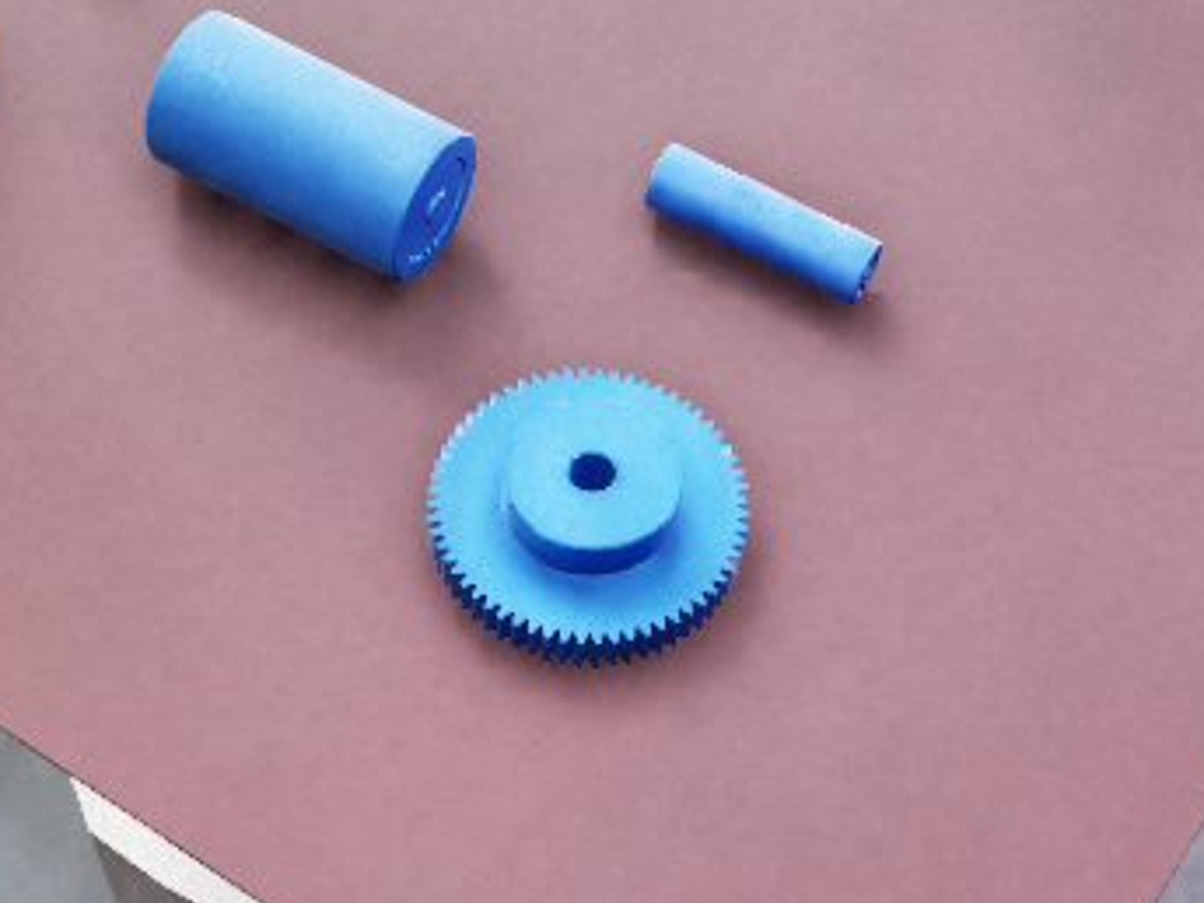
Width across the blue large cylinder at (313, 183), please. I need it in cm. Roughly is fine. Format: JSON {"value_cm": 3}
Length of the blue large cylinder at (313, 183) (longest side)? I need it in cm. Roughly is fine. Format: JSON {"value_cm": 7}
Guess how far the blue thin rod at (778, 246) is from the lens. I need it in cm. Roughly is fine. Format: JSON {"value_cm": 47}
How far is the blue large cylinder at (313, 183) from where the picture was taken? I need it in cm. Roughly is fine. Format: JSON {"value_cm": 44}
